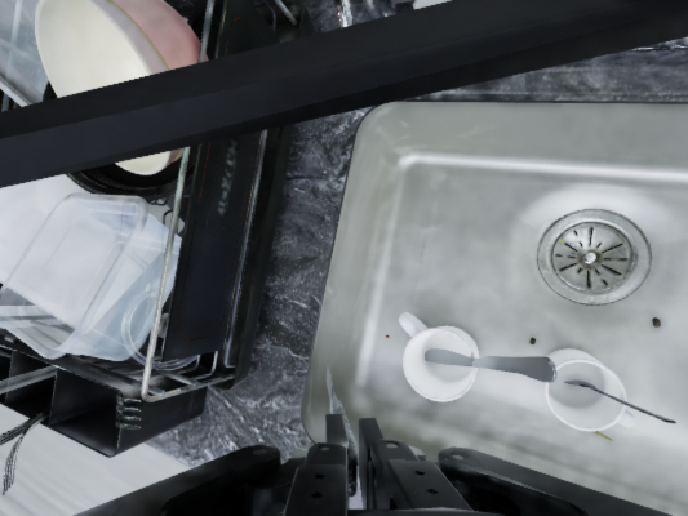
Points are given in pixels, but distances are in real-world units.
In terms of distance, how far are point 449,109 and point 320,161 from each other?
0.151m

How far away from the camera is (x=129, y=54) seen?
381mm

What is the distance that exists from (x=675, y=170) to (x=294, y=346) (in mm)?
460

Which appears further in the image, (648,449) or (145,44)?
(648,449)

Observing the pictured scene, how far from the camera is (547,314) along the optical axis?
49.4 centimetres

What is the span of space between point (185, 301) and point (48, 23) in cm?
25.9

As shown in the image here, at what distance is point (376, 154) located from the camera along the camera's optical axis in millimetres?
514

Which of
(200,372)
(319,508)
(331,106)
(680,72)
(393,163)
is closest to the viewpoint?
(331,106)

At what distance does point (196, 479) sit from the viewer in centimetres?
9.5

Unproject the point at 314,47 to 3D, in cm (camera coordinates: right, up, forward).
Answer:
(-0.2, 1.1, 2.2)

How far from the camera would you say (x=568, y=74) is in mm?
376

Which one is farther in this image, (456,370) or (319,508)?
(456,370)

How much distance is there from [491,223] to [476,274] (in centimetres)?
6.7

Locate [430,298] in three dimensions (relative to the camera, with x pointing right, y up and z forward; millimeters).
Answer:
(116, -55, 545)

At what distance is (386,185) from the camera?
56.2cm

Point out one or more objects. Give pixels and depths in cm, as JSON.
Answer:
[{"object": "sink drain strainer", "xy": [596, 253], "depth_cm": 50.2}, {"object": "clear rectangular container", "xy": [56, 308], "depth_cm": 40.9}, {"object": "dish rack", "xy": [236, 183], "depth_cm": 38.9}]

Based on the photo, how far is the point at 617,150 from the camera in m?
0.449

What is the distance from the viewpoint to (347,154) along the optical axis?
0.453m
